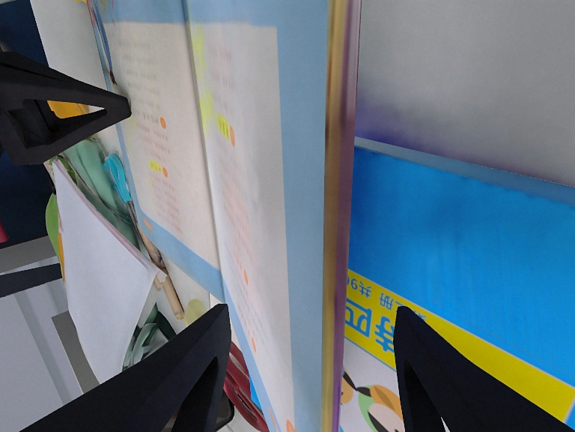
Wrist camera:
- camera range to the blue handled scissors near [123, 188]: 0.44 metres
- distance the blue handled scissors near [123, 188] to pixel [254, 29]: 0.38 metres
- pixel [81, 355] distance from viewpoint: 1.28 metres
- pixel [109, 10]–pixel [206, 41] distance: 0.15 metres
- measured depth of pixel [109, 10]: 0.27 metres
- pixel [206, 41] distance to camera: 0.17 metres
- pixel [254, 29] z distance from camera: 0.10 metres
